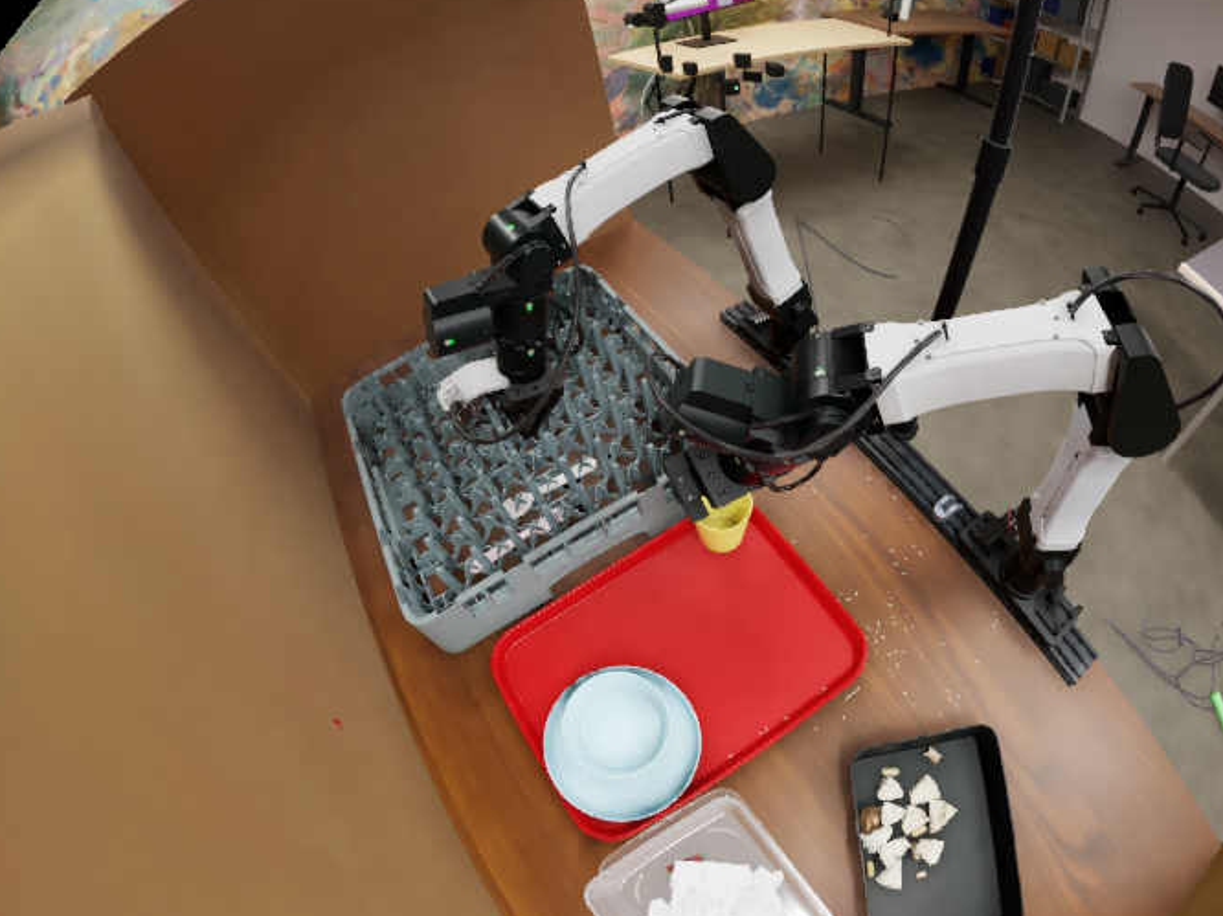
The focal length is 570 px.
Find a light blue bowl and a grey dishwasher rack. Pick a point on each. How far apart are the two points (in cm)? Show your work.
Light blue bowl: at (621, 705), depth ≈ 63.6 cm
Grey dishwasher rack: at (601, 529), depth ≈ 70.5 cm
Difference in the image plane ≈ 20.7 cm
Depth difference = 70.5 − 63.6 = 6.9 cm
Total distance = √(difference in the image plane² + depth difference²) = √(20.7² + 6.9²) = 21.8 cm
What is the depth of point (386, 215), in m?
0.826
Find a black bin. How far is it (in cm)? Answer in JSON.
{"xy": [985, 856], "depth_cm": 51.8}
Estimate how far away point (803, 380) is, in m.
0.387
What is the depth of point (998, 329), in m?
0.320
